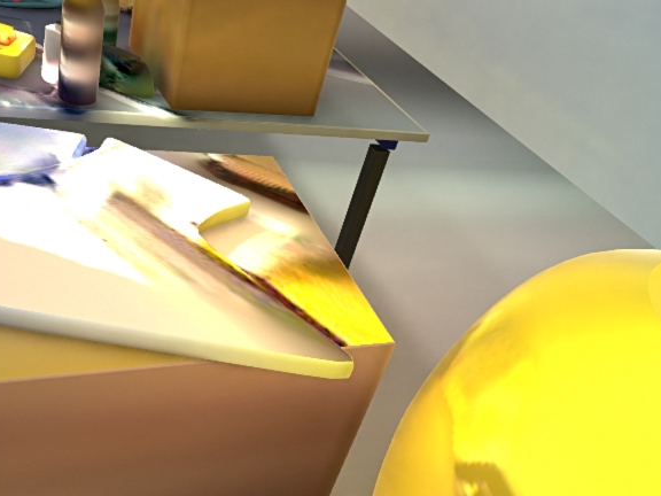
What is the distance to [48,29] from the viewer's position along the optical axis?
1.088m

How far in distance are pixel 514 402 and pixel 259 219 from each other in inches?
17.91

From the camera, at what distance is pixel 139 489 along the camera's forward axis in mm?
842

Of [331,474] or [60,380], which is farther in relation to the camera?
[331,474]

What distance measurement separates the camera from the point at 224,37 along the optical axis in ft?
3.712

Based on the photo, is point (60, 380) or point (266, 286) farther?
point (266, 286)

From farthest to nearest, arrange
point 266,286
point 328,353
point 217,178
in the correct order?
point 217,178, point 266,286, point 328,353

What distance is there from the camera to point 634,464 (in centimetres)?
67.6

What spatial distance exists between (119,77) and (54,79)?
106 mm

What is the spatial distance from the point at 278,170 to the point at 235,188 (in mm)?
117

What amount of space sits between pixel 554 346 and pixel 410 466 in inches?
10.61

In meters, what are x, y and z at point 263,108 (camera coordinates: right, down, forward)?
(-0.125, -0.259, 1.250)

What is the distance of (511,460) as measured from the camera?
2.501ft

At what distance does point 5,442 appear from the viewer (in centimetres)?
70.2

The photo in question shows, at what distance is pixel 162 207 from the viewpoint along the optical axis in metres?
0.924

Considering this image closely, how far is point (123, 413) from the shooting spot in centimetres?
74.7

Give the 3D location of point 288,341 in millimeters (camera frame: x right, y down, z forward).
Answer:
(-48, 107, 773)
